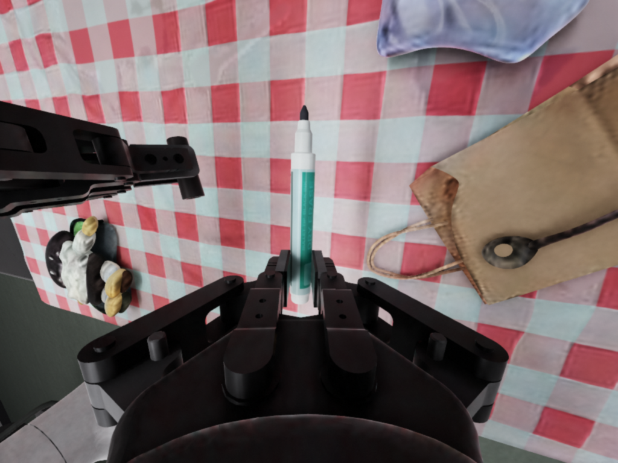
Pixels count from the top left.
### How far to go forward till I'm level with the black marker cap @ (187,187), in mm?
32 millimeters

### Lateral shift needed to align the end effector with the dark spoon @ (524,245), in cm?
19.9 centimeters right

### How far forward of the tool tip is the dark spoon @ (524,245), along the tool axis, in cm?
4.3 centimeters

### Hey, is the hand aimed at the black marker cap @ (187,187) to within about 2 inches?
No

